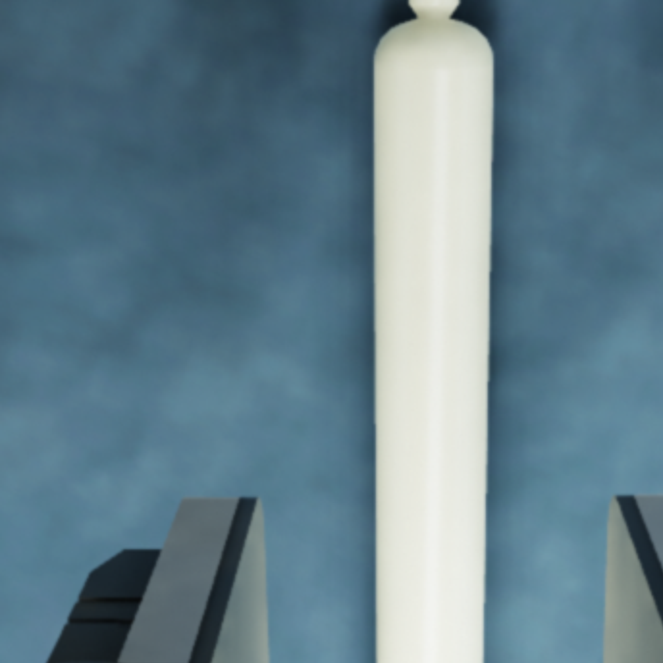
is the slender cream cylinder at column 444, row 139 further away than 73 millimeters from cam yep
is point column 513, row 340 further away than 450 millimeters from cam nope
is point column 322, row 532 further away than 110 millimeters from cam yep
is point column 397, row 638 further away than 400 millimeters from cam nope
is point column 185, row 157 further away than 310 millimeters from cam nope
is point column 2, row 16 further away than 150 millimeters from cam yep
